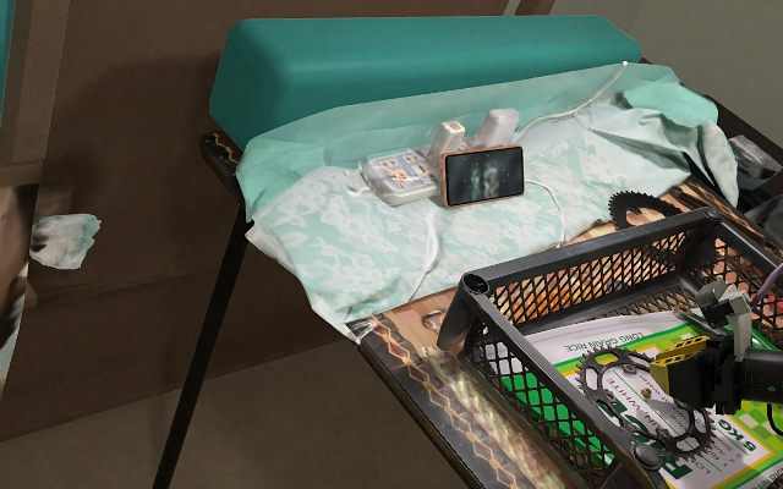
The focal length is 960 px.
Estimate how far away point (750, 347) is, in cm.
103.1
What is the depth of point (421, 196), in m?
1.286
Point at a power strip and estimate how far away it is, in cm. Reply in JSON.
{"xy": [414, 175], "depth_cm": 128.5}
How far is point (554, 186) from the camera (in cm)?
142.9
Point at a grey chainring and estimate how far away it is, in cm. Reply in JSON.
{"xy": [601, 393], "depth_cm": 107.7}
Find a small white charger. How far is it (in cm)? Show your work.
Position in the image: (454, 132)
Edge pixels: (435, 168), (455, 121)
Apparent span = sqrt((455 - 435)^2 + (168 - 121)^2) = 51 px
Real span: about 6.9 cm
Distance = focal length * real span / apparent span = 960 * 6.9 / 51 = 129.9 cm
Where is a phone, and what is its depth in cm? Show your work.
Position in the image: (499, 165)
Edge pixels: (479, 149), (485, 202)
Apparent span = sqrt((485 - 479)^2 + (202 - 149)^2) = 53 px
Real span: about 7.5 cm
Distance = focal length * real span / apparent span = 960 * 7.5 / 53 = 135.8 cm
